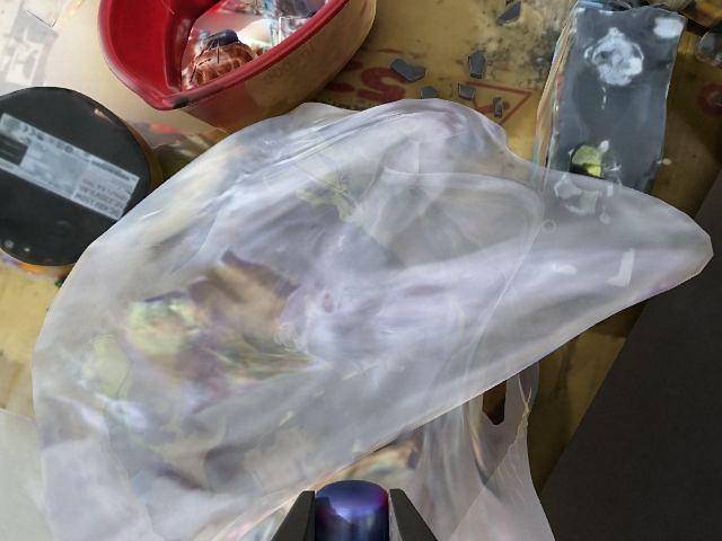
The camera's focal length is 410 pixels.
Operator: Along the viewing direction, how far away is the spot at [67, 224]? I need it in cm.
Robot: 28.9 centimeters
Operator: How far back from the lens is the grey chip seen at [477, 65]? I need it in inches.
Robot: 11.9 inches
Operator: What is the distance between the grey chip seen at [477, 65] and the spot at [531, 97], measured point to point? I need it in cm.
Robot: 4.7 centimeters
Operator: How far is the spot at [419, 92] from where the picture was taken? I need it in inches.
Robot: 12.3 inches
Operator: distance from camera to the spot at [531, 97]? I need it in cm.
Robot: 30.1 centimeters
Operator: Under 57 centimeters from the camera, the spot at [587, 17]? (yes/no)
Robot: Yes
